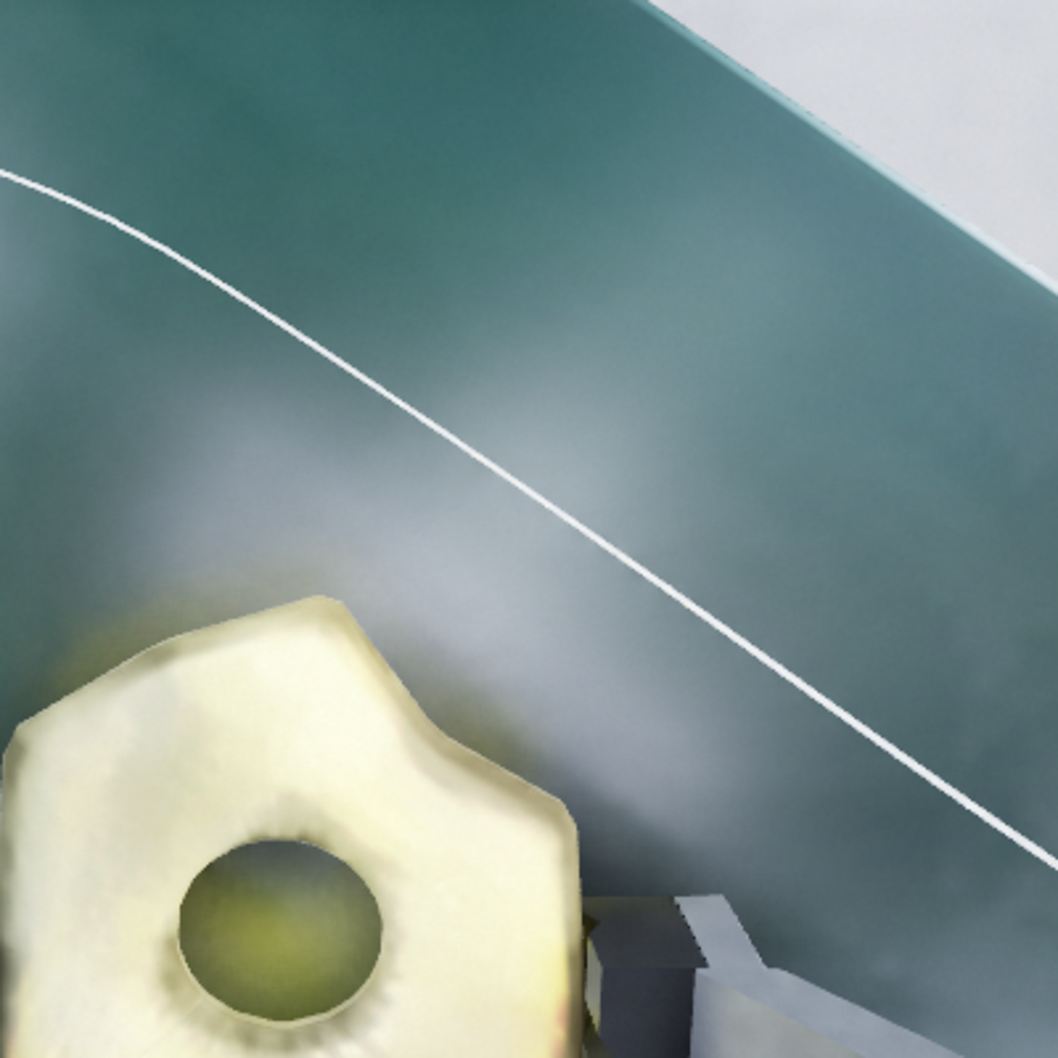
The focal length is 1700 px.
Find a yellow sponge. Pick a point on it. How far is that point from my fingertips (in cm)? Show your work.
Where the fingertips would meet: at (287, 956), depth: about 16.9 cm
Yellow sponge: at (197, 784), depth: about 15.6 cm
Forward = object depth - fingertip depth = 15.6 - 16.9 = -1.3 cm
Right of the fingertips: about -0.8 cm
Down from the fingertips: about -1.9 cm
Straight-line distance = sqrt(forward^2 + right^2 + down^2) = sqrt((-1.3)^2 + (-0.8)^2 + (-1.9)^2) = 2.4 cm
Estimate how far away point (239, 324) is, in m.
0.17
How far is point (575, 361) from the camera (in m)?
0.17
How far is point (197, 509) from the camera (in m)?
0.18
